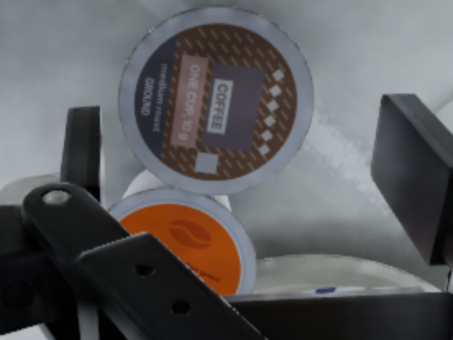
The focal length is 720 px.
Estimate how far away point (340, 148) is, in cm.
23.6
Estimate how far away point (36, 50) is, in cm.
23.2
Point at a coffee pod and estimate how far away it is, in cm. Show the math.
Position in the image: (237, 115)
Edge pixels: (118, 100), (313, 100)
Apparent span = 313 − 118 = 195 px
Physical span ≈ 5.0 cm
Depth = focal length × physical span / apparent span = 720 × 5.0 / 195 = 18.5 cm
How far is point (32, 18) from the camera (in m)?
0.23
